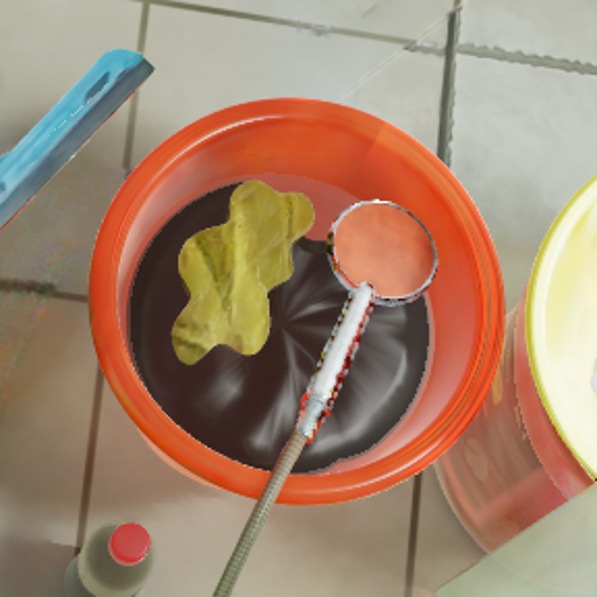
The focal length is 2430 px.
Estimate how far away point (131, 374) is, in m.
1.900
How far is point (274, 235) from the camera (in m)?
2.009
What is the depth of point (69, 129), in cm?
202.4
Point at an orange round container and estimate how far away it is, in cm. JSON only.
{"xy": [297, 144], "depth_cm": 201.7}
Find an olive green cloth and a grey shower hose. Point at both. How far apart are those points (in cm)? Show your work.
Olive green cloth: at (218, 287), depth ≈ 199.4 cm
Grey shower hose: at (245, 539), depth ≈ 186.7 cm
Offset in the image plane ≈ 19.6 cm
Depth offset = 199.4 - 186.7 = 12.7 cm
Total distance = √(offset in the image plane² + depth offset²) = √(19.6² + 12.7²) = 23.4 cm
